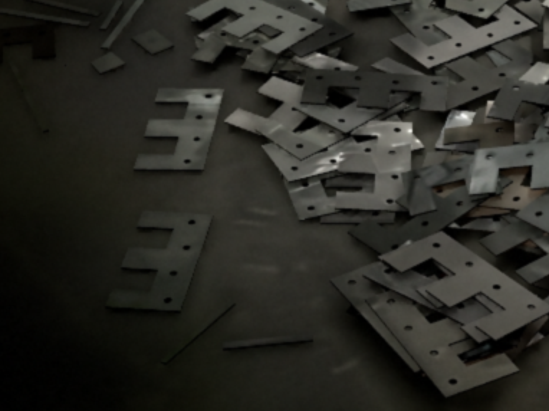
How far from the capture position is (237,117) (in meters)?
1.43

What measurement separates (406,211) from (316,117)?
0.12 meters

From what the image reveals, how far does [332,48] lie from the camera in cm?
149.7

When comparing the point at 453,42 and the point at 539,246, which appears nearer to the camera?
the point at 539,246

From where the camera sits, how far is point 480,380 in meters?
1.17

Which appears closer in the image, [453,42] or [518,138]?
[518,138]

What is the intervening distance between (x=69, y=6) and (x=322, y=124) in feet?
0.91

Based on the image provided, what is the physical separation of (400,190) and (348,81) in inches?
5.11

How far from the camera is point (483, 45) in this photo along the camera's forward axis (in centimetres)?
149.2

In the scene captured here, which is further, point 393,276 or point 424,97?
point 424,97

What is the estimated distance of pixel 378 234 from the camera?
130.9 centimetres

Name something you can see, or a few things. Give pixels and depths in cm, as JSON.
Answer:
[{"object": "grey hinge leaf", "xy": [312, 92], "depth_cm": 143.5}]

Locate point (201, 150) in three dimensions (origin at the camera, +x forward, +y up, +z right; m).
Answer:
(1.411, 0.039, -0.051)

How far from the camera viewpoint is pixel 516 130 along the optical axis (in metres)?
1.39

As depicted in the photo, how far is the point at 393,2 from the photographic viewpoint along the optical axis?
1.54m

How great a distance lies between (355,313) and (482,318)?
0.08 m

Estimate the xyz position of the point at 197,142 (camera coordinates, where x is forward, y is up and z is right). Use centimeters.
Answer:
(141.9, 4.4, -5.4)

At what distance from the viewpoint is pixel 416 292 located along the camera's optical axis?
1.23m
